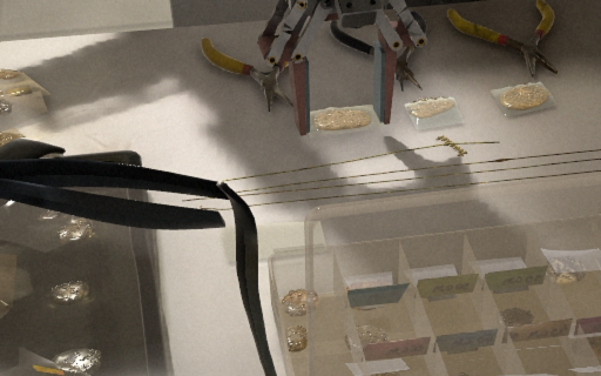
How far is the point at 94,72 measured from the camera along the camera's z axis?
1035 millimetres

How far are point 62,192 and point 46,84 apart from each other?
0.513m

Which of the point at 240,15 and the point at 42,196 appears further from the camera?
the point at 240,15

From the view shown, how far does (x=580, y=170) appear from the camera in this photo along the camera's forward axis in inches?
35.38

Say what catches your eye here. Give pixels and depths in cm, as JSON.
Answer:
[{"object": "black handled pliers", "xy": [349, 39], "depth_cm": 105.3}, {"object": "yellow handled pliers", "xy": [472, 29], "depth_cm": 106.3}]

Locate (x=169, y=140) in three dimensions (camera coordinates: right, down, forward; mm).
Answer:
(-99, -36, 946)

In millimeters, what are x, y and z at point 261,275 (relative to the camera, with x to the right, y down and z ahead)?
(-25, 57, 809)

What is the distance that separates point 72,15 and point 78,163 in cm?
228.6

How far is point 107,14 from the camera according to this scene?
9.108 feet

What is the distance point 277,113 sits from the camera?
0.974m

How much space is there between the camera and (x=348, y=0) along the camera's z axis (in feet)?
2.700

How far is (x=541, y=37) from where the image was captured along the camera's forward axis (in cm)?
105.6

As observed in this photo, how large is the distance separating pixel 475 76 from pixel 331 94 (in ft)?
0.393

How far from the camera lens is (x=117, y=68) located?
103.9 centimetres

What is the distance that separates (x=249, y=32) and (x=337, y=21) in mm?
77

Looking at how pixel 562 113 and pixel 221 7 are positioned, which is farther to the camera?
pixel 221 7

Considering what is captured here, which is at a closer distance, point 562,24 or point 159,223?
point 159,223

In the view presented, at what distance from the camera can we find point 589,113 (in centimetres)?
96.3
